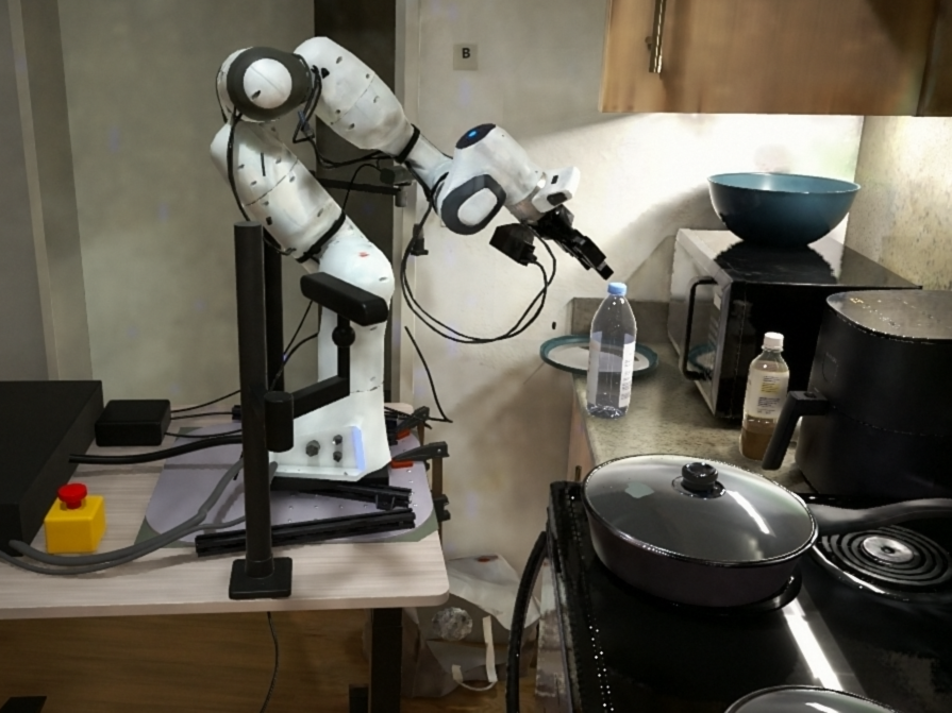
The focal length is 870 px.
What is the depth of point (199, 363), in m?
2.694
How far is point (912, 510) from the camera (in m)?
1.022
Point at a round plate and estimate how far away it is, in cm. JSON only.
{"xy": [572, 360], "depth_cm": 194.4}
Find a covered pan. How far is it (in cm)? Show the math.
Location: (733, 511)
Opposite edges: (580, 489), (817, 532)
Size in pixels = sqrt((817 - 580)**2 + (532 - 489)**2) = 241 px
True size ~ 26.8 cm
Depth = focal length * true size / size in pixels = 870 * 26.8 / 241 = 96.7 cm
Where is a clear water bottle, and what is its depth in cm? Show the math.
Location: (615, 350)
Opposite edges: (605, 419), (616, 294)
Size in pixels = sqrt((616 - 605)**2 + (419 - 294)**2) = 125 px
True size ~ 23.6 cm
Depth = focal length * true size / size in pixels = 870 * 23.6 / 125 = 164.3 cm
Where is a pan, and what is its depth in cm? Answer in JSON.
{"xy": [699, 582], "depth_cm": 95.0}
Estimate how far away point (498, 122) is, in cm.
197.6
